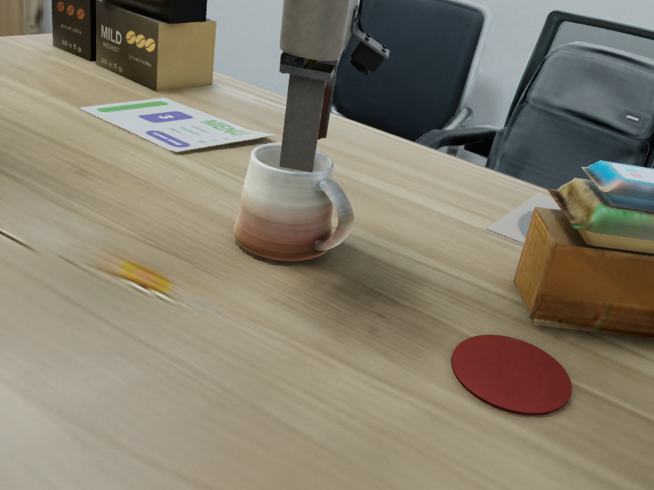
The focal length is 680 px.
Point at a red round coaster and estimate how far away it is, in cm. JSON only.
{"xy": [508, 385], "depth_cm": 49.6}
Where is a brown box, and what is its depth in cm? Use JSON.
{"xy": [640, 306], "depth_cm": 58.4}
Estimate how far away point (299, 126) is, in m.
0.53
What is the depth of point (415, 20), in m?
1.91
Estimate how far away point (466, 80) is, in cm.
184.2
